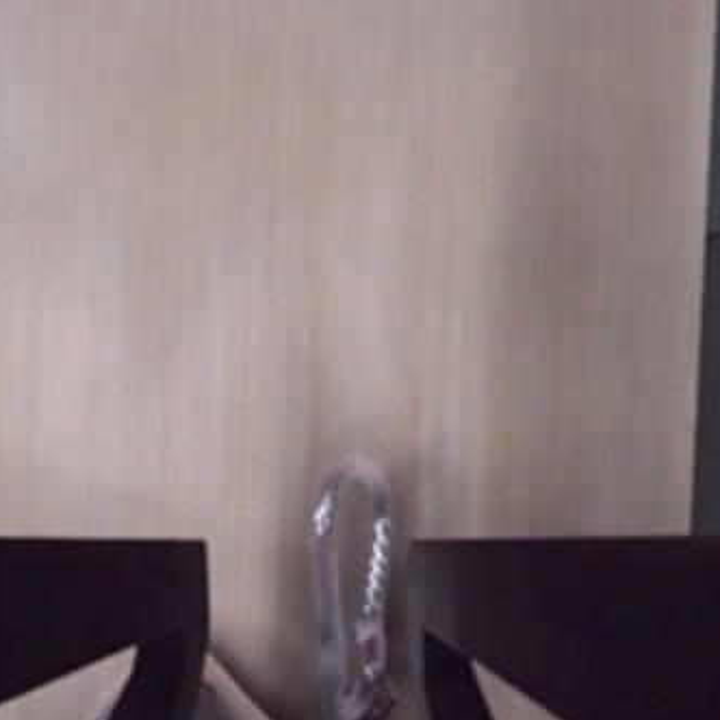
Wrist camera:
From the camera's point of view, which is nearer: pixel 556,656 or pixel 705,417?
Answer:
Pixel 556,656
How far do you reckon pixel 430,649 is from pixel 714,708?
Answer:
Approximately 2.2 inches
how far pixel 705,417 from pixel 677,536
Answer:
Approximately 19.8 inches
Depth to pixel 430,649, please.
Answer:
Approximately 2.9 inches
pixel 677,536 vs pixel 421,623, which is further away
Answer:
Pixel 421,623
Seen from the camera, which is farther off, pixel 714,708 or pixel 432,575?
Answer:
Pixel 432,575
